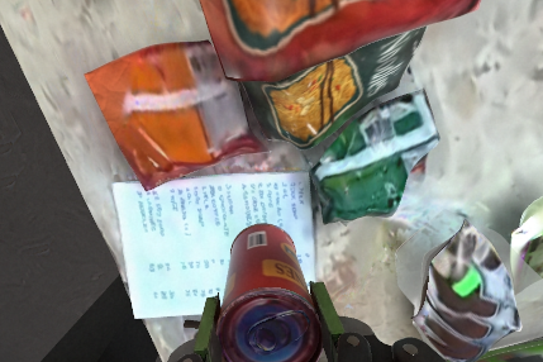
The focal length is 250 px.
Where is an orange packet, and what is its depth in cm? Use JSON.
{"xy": [182, 95], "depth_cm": 22.0}
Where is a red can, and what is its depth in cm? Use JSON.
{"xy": [265, 270], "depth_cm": 13.7}
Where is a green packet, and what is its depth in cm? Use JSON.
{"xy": [367, 151], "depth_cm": 22.1}
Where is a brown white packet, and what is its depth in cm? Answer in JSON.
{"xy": [463, 282], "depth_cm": 21.2}
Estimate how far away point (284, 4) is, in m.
0.14
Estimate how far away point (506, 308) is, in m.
0.21
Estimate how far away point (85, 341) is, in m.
0.40
